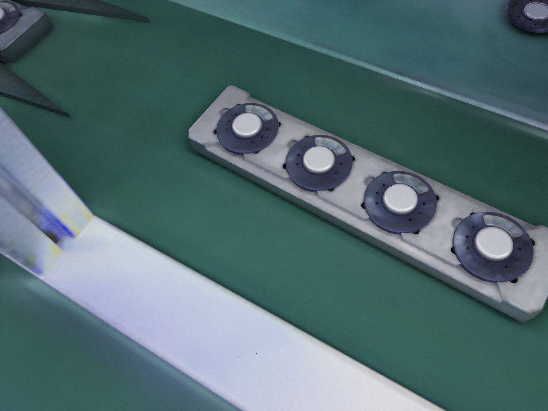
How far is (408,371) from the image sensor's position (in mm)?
234

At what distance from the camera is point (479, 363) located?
232 millimetres

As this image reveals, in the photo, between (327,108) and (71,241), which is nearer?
(71,241)

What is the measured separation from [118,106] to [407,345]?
236 millimetres

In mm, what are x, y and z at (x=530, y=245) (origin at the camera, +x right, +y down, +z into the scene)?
(125, 20, 243)

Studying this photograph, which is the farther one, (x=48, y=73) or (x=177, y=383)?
(x=48, y=73)

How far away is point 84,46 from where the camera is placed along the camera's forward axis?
14.58 inches

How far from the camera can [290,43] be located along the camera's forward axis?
351 mm

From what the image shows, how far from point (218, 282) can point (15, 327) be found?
10.9 centimetres

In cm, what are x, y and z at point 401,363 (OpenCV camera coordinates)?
(6.0, 7.5, 23.6)

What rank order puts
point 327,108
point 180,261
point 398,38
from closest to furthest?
point 180,261, point 327,108, point 398,38

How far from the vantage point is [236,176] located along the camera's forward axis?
0.298 metres

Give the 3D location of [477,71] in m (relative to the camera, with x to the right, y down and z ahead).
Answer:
(0.130, -0.086, 0.319)

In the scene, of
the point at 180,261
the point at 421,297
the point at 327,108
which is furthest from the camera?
the point at 327,108

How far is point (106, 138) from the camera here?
32.3 centimetres

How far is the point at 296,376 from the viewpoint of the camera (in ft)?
0.769

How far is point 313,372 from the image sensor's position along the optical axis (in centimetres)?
23.5

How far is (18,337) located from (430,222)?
0.222 meters

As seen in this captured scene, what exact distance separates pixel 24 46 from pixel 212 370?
0.283 meters

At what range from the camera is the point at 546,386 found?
0.736ft

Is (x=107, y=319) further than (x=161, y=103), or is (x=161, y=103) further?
(x=161, y=103)

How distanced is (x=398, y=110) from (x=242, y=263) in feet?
0.450

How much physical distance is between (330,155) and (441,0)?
16.7 centimetres
